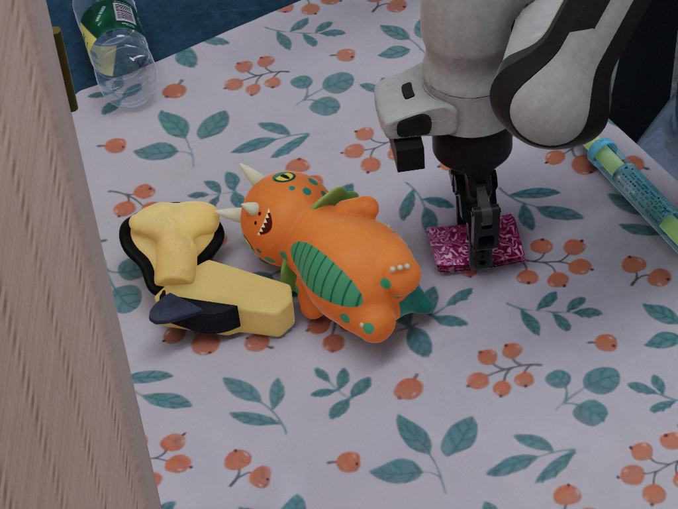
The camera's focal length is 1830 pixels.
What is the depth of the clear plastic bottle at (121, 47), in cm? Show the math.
True size ≈ 6.3 cm
Endpoints: (90, 58), (146, 39)
Apparent size = √((146 - 90)² + (58 - 39)²) = 59 px
Depth = focal length · true size / apparent size = 1830 · 6.3 / 59 = 195.4 cm
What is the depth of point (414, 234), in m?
1.821
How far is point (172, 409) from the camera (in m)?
1.688
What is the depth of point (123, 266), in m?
1.812
